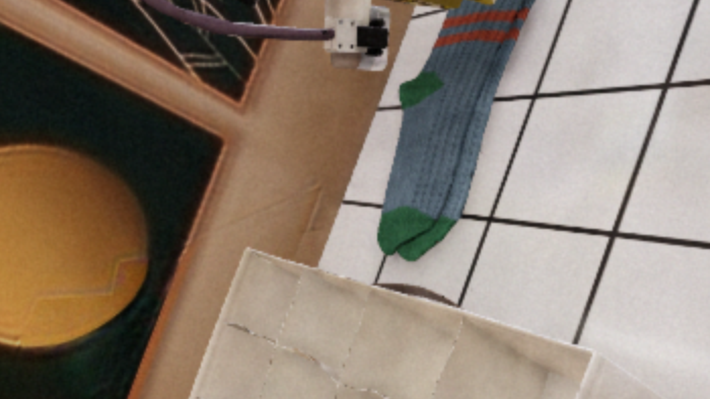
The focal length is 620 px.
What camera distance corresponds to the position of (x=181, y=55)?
596 mm

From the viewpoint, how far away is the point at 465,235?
1.572 feet

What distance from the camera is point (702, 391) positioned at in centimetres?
31.2

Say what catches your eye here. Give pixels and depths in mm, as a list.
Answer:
- blue sock (431, 120): 551 mm

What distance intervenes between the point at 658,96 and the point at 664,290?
13.0cm

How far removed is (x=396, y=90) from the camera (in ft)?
2.059

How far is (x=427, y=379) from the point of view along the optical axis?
0.427m

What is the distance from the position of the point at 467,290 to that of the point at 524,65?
186 millimetres

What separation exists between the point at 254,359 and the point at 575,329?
271 mm

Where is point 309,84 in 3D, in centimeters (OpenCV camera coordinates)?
(-5.0, -11.7, 68.1)

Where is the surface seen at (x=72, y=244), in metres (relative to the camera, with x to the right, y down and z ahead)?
(-0.252, 0.043, 0.541)

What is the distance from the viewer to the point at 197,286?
61.4 cm

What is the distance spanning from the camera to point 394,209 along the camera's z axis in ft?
1.770

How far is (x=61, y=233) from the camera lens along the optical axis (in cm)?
53.6

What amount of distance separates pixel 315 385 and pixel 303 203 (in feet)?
0.850
